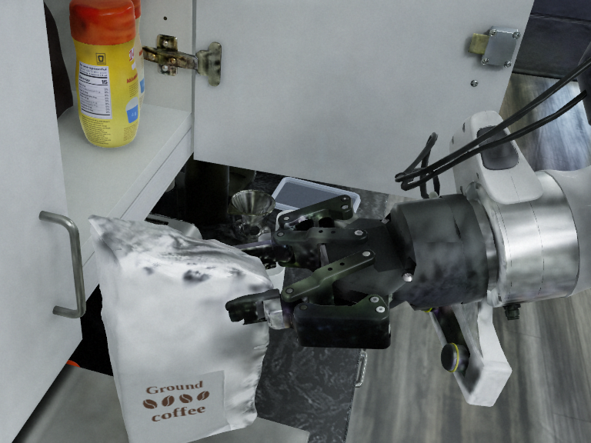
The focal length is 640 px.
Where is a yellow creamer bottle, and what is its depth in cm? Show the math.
Position in the image: (104, 89)
Edge pixels: (77, 93), (138, 89)
Apparent size = √((138 − 77)² + (93 − 89)²) = 61 px
True size ≈ 7.2 cm
Distance from the camera = focal length × true size ÷ apparent size = 640 × 7.2 ÷ 61 = 75.5 cm
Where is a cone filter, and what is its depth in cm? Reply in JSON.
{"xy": [250, 201], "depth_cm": 156.4}
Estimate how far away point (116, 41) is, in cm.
72.2
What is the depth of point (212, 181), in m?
1.502
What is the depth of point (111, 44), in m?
0.722
